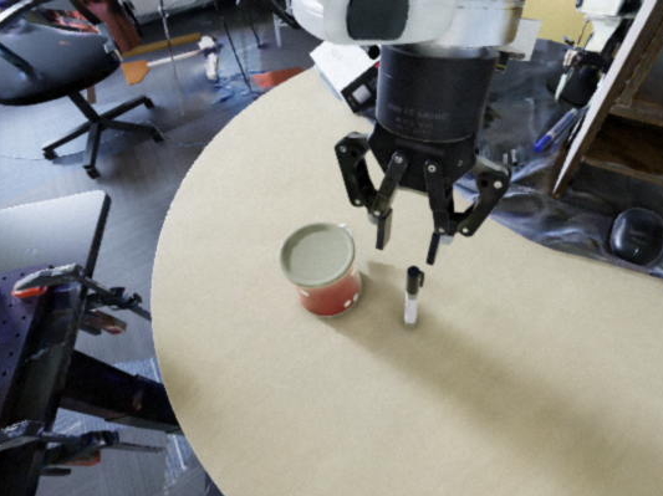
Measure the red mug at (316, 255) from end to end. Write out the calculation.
Actual size ≈ 12.8 cm
Edge pixels: (311, 222), (326, 316)
Size in pixels = √((326 − 311)² + (316 − 222)²) = 95 px
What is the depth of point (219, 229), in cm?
57.5
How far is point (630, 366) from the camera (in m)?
0.418
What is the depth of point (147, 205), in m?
1.607
